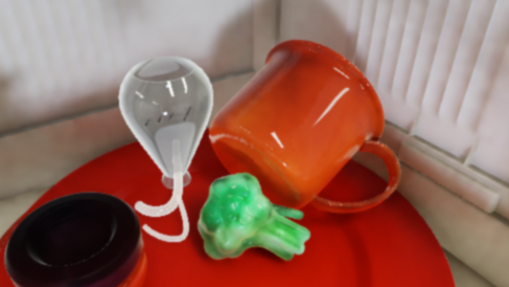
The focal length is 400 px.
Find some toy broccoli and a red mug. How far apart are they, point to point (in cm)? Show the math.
Toy broccoli: pixel (235, 222), depth ≈ 21.1 cm
Red mug: pixel (294, 142), depth ≈ 21.2 cm
Offset in the image plane ≈ 5.2 cm
Depth offset = 21.2 - 21.1 = 0.1 cm
Distance = sqrt(offset in the image plane^2 + depth offset^2) = sqrt(5.2^2 + 0.1^2) = 5.2 cm
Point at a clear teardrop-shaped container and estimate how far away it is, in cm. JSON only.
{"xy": [153, 97], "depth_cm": 24.0}
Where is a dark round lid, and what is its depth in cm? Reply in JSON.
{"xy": [85, 247], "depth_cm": 20.0}
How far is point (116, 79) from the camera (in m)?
0.310
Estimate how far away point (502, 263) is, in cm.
21.4
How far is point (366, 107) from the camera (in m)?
0.230
